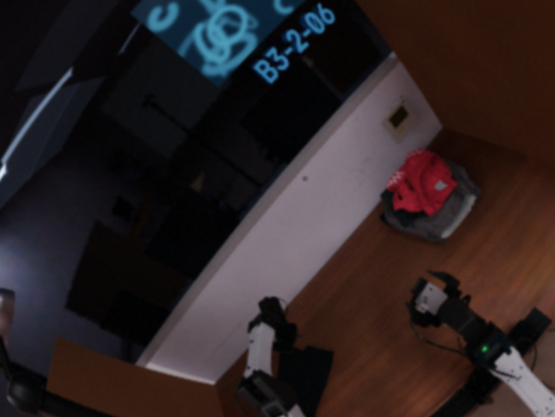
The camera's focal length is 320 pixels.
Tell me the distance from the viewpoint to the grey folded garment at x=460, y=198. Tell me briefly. 88.3 centimetres or so.
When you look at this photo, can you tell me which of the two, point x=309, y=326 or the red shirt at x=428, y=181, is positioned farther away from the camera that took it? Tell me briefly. That's point x=309, y=326.
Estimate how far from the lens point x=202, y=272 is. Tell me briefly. Somewhere near 115.8 centimetres.
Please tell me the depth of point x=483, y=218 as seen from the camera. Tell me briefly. 83.0 centimetres or so.
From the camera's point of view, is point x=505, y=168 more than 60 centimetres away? Yes.
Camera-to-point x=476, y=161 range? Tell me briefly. Estimated at 94.9 centimetres.
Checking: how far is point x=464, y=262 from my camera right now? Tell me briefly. I'd say 81.1 centimetres.
